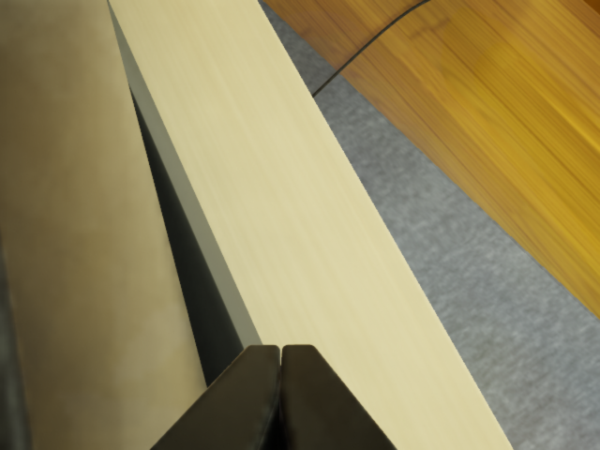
> Of the surface at [15, 253] and the surface at [71, 282], which has the smaller depth?
surface at [15, 253]
> Could you tell me how far apart the surface at [180, 212] and the surface at [105, 106] really are, in centimeters? Roughly is fine. Leave out the unit.
13
> Could you tell me how far apart the surface at [71, 282] and the surface at [15, 253] really are, in centimeters? Roughly is fine. Leave out the unit.
2
